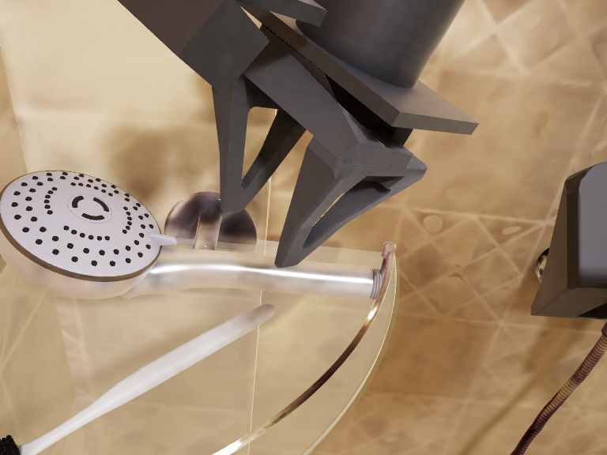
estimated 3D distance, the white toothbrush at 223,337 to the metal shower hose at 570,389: 52.7 centimetres
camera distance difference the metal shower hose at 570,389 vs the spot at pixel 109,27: 35.3 centimetres
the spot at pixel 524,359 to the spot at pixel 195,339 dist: 53.3 centimetres
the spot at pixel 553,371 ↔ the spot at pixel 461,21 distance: 47.9 centimetres
